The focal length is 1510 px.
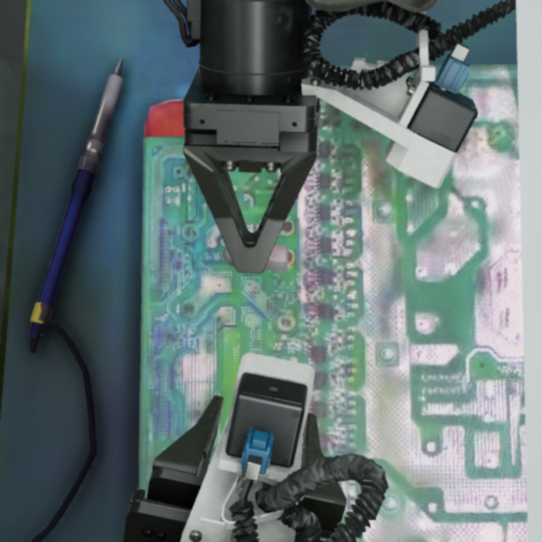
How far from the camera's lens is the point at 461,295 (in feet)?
2.964

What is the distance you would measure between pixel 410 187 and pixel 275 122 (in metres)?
0.203

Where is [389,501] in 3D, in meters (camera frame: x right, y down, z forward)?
(0.068, 0.134, 0.875)

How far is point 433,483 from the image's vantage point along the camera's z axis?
2.879 feet

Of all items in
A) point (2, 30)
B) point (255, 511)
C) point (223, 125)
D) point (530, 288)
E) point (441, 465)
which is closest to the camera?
point (530, 288)

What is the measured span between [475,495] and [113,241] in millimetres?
298

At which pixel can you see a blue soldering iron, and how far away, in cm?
[81,188], 99.9 cm

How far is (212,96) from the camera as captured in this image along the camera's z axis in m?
0.741

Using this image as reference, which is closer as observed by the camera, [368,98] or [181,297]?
[368,98]

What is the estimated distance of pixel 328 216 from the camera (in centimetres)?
91.4

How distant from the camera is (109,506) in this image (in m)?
0.960

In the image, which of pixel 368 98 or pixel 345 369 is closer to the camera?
pixel 368 98

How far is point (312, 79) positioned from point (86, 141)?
0.989 feet

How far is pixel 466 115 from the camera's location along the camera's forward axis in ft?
2.509

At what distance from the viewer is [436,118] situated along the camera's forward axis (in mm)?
766

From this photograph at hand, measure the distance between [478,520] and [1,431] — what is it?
0.313 m

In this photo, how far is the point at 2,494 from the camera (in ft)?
3.154

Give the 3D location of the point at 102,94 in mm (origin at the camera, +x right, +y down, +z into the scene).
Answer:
(-115, -121, 1031)
